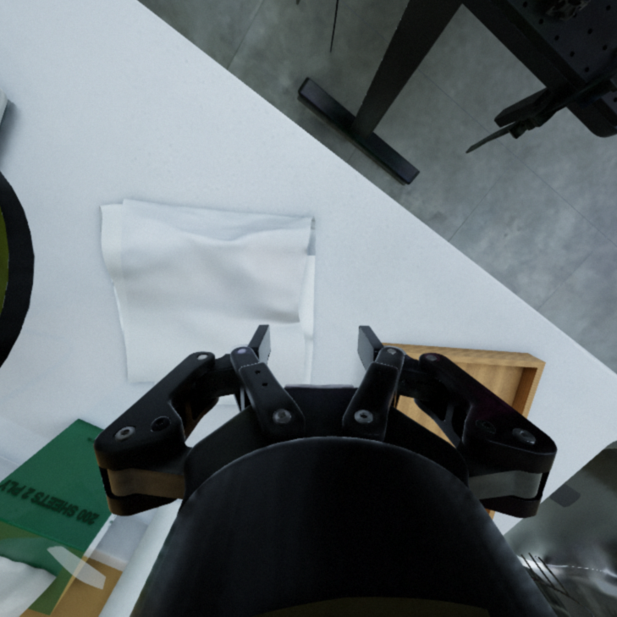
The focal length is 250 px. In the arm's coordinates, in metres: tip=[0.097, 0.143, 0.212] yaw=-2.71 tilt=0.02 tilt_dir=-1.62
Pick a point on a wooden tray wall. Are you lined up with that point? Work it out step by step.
Wooden tray wall: at (530, 380)
Spot straight below the gripper: (309, 292)
Error right in the image: about 0.285 m
Error up in the image: about -0.112 m
Image right, in the arm's axes = (cos(yaw), sin(yaw)) = (cos(-2.71), sin(-2.71)) = (-0.908, -0.418)
Image up, in the arm's axes = (-sin(yaw), cos(yaw)) = (0.418, -0.908)
Move = error right * image right + error up * image up = 0.285 * (-0.908, -0.418) + (-0.112) * (0.418, -0.908) = (-0.306, -0.017) m
Target = tip + move = (0.097, 0.143) + (-0.306, -0.017) = (-0.209, 0.126) m
Length of the move = sqrt((-0.306)^2 + (-0.017)^2) = 0.306 m
Lined up (within 0.02 m)? 0.306 >= 0.02, so no
